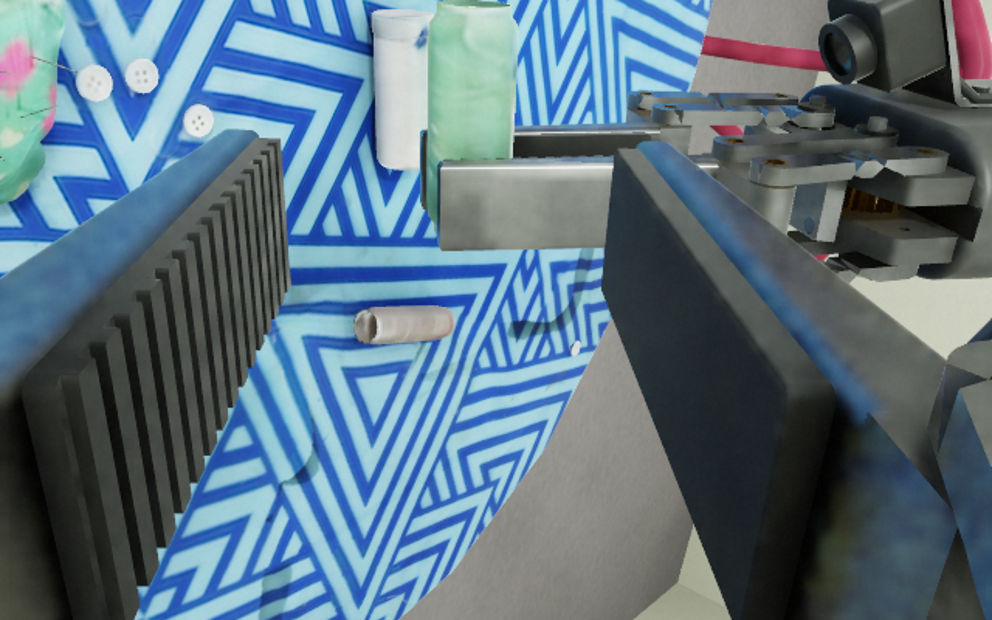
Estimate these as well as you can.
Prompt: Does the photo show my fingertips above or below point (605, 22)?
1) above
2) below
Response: 2)

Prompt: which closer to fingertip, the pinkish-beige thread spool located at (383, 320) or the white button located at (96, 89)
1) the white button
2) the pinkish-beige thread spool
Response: 1)

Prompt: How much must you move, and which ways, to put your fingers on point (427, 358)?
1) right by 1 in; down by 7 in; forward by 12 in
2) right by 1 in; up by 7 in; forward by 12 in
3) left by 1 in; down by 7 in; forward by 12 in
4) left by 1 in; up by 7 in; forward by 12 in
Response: 3)

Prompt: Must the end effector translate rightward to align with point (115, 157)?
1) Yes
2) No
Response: 2)

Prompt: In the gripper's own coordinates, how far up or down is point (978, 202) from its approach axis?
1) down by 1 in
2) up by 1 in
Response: 1)

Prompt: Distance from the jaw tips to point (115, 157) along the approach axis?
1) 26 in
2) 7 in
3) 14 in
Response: 2)

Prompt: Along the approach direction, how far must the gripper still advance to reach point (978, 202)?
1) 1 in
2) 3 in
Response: 2)

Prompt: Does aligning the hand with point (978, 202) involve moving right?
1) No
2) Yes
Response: 2)

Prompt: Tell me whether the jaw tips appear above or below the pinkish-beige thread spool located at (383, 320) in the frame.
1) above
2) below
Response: 1)

